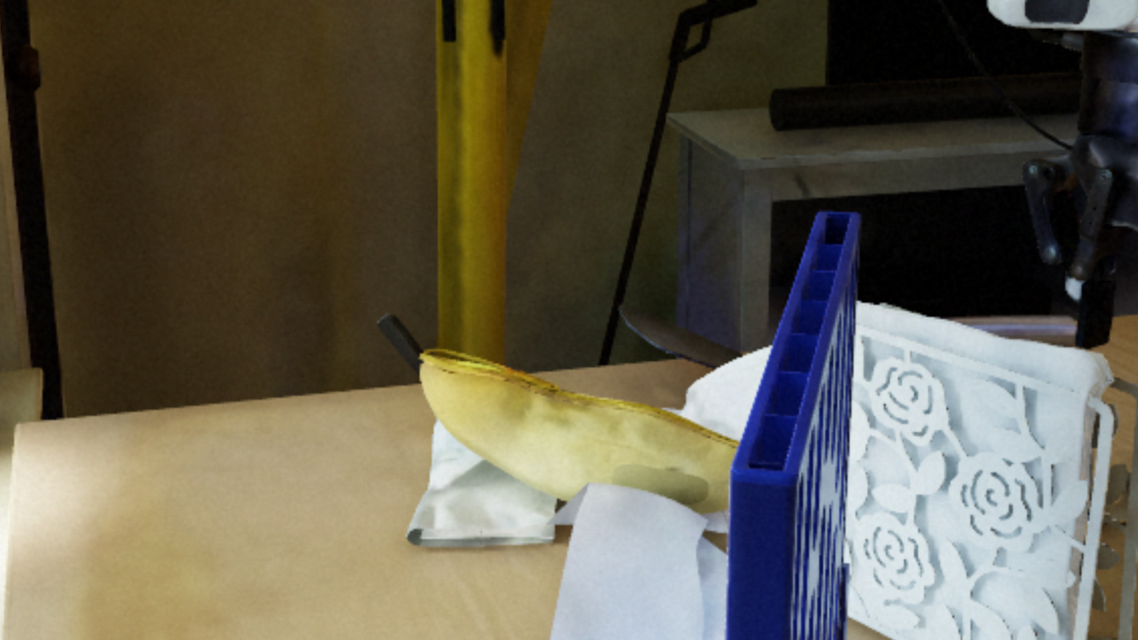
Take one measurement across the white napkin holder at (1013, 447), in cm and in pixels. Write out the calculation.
True span ~ 13.6 cm
Opposite edges: (851, 518), (1137, 541)
Span in pixels = sqrt((1137 - 851)**2 + (541 - 518)**2) = 287 px
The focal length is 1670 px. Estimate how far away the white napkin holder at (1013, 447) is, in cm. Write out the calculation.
Depth = focal length * true span / span in pixels = 1670 * 13.6 / 287 = 79.1 cm
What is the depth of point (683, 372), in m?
1.191
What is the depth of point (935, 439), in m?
0.784
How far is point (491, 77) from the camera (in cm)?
143.6
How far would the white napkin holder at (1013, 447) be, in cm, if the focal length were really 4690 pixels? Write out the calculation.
Depth = focal length * true span / span in pixels = 4690 * 13.6 / 287 = 222.2 cm
